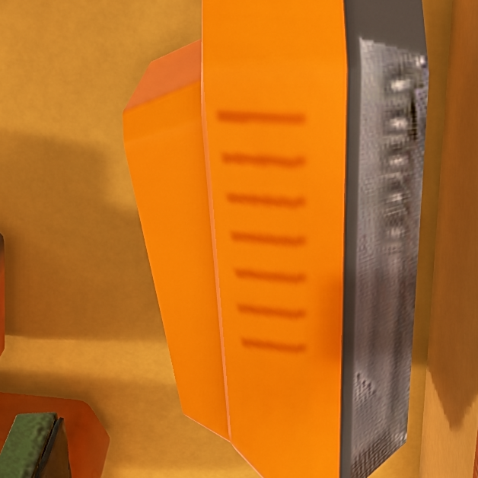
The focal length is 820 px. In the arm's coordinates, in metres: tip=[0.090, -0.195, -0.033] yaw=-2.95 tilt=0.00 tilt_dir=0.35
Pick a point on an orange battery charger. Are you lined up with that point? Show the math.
Orange battery charger: at (307, 157)
Going straight down, the gripper lands at: (275, 306)
Gap right in the image: about 0.008 m
Gap up in the image: about 0.038 m
Image right, in the arm's axes = (cos(yaw), sin(yaw)) = (cos(-2.95), sin(-2.95)) = (-0.982, -0.190)
Image up, in the arm's axes = (-sin(yaw), cos(yaw)) = (0.190, -0.982)
Move = gap right * image right + gap up * image up = 0.008 * (-0.982, -0.190) + 0.038 * (0.190, -0.982) = (-0.001, -0.039) m
Goal = tip + move = (0.090, -0.195) + (-0.001, -0.039) = (0.089, -0.234) m
Length of the move = sqrt((-0.001)^2 + (-0.039)^2) = 0.039 m
Lined up (within 0.02 m)? 0.039 >= 0.02, so no
